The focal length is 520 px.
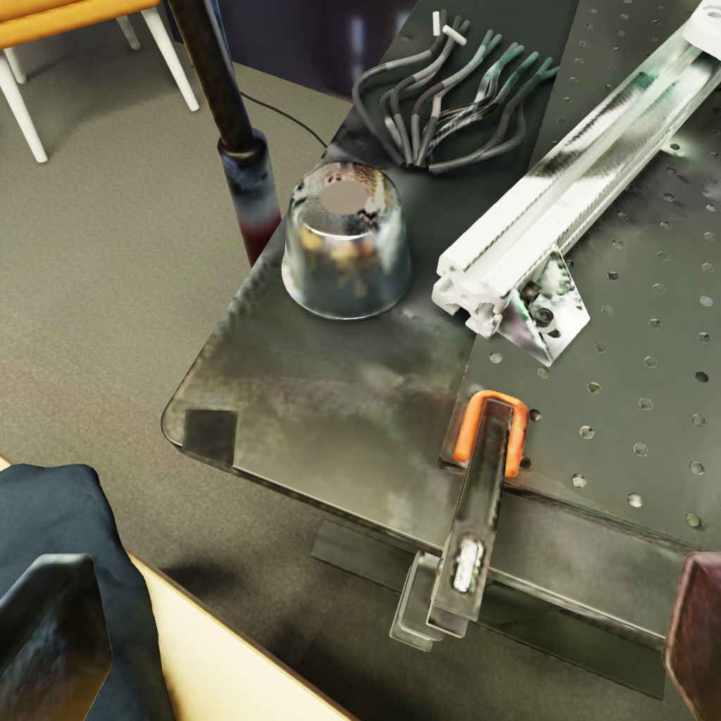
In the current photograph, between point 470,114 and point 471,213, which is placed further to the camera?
point 470,114

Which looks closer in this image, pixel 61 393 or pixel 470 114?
pixel 470 114

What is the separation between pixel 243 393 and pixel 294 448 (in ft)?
0.14

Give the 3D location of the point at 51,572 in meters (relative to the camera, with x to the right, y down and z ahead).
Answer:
(-0.042, 0.029, 0.070)

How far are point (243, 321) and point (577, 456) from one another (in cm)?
19.1

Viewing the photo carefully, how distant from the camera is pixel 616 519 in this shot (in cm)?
23.2

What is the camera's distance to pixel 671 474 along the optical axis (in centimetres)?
24.2

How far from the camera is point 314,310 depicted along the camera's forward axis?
0.30 meters

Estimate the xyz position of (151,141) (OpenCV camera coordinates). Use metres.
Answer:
(-0.623, -0.655, 1.550)

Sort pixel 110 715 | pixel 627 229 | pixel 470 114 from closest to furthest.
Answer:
pixel 110 715 < pixel 627 229 < pixel 470 114

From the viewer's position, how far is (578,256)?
306mm

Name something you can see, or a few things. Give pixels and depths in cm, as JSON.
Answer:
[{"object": "chair", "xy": [64, 17], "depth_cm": 125.6}, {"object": "steel cup", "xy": [348, 243], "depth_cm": 25.7}]

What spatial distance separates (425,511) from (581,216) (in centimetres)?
17.1

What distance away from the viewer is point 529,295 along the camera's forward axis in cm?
26.5

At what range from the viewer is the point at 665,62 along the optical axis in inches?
13.15

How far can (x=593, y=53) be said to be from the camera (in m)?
0.41

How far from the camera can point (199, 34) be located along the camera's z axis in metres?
0.25

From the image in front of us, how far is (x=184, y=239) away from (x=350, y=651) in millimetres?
1039
